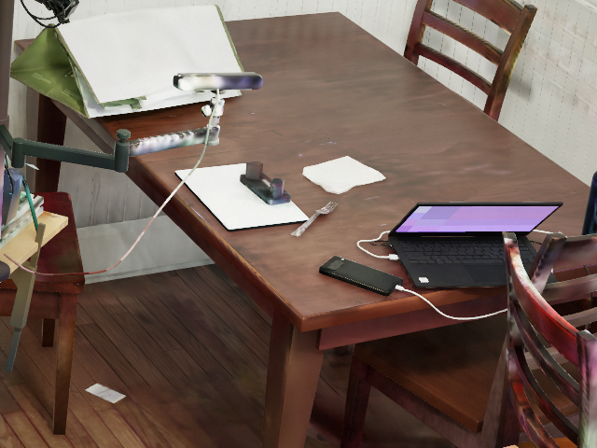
Relative to the camera, the white sheet at [340, 182] sits at a depth of 4.44 metres.
In this image, the depth of the phone at [354, 270] is roughly 4.05 metres.
Of point [5, 23] and point [542, 63], the lower depth value goes to point [5, 23].
